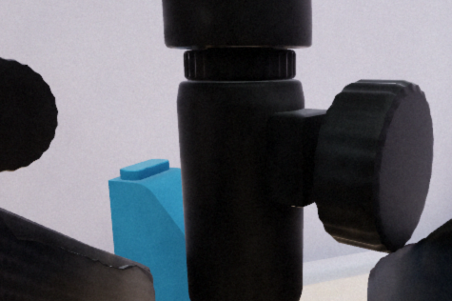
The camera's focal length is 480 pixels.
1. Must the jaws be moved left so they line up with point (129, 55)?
Yep.
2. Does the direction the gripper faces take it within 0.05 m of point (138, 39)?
Nope.
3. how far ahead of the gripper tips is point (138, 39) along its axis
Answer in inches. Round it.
10 in more.
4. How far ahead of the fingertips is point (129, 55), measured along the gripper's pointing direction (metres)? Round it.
About 0.25 m, forward only.
